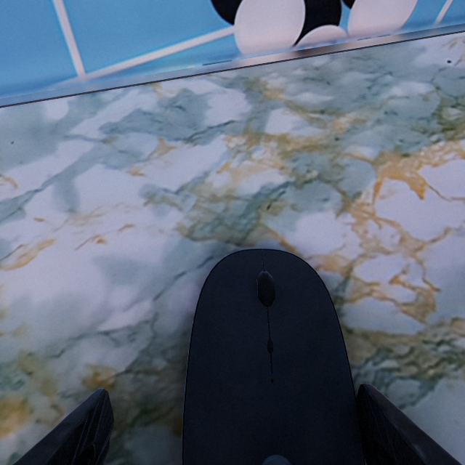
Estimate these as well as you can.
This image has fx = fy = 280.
depth at pixel column 155, row 420: 10.7 centimeters.
camera range to pixel column 107, row 234: 14.0 centimeters.
jaw tip to pixel column 217, row 324 distance: 2.6 centimeters.
TCP lateral offset to pixel column 107, row 234: 6.3 centimeters left.
sideways and up-down end effector shift to pixel column 155, row 420: 3.0 centimeters left; 1.9 centimeters down.
up-down alignment to pixel column 107, row 234, tool frame: 3.3 centimeters up.
